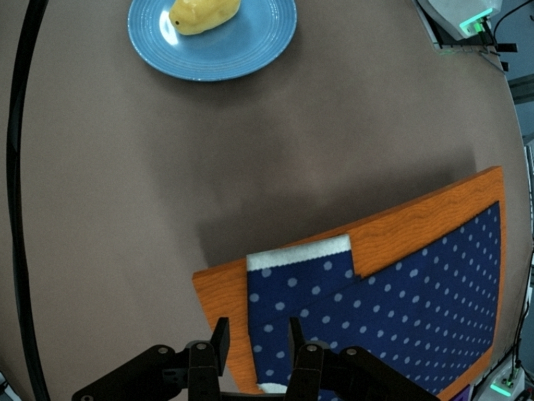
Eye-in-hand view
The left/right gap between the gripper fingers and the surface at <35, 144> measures 28.5 centimetres left.
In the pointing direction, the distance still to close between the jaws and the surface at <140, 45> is 7.9 centimetres.
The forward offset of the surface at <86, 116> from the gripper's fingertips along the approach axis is 9.3 centimetres.
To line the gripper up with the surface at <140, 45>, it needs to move 13.5 centimetres left.
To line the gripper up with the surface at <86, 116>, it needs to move 20.6 centimetres left.
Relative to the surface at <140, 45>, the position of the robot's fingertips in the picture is lower.
